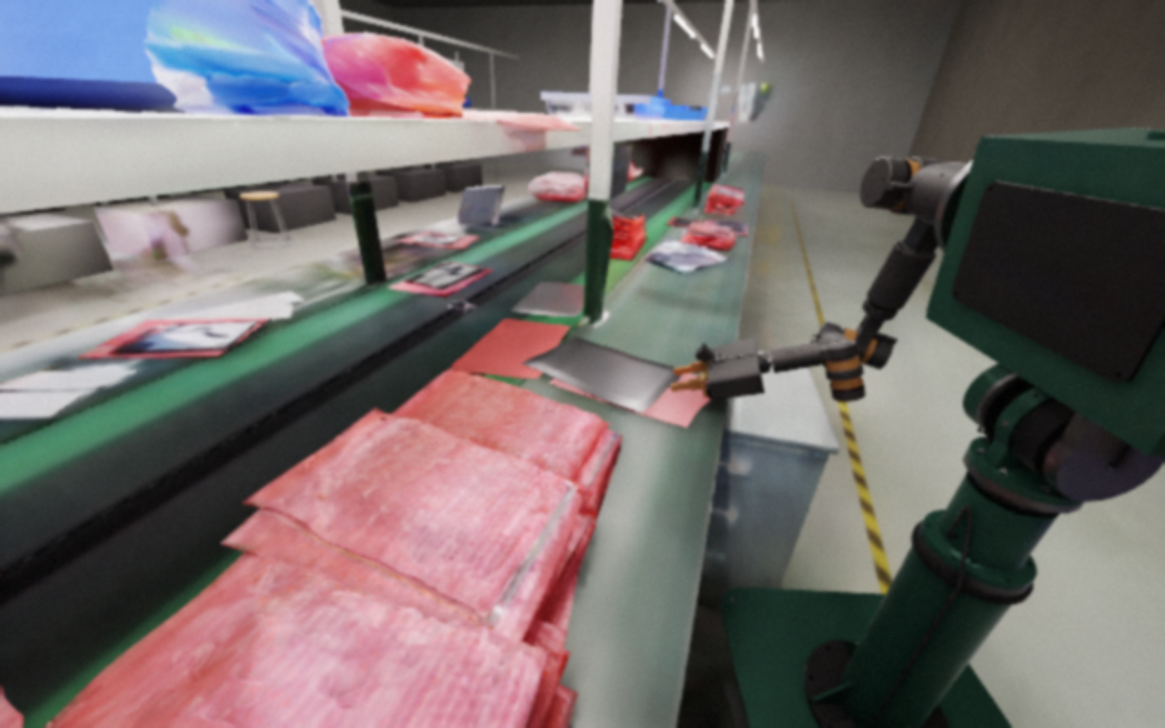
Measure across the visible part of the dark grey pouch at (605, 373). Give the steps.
Real size ≈ 28.1 cm
Opposite edges: (540, 354), (664, 391)
Apparent size = √((664 - 540)² + (391 - 354)²) = 129 px
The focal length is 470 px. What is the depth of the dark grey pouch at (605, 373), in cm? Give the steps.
Distance = focal length × real size / apparent size = 470 × 28.1 / 129 = 102.4 cm
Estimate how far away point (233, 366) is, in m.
0.95
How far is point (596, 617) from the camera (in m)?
0.51
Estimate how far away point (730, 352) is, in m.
0.87
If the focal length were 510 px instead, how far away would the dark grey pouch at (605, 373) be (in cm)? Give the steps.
Distance = focal length × real size / apparent size = 510 × 28.1 / 129 = 111.1 cm
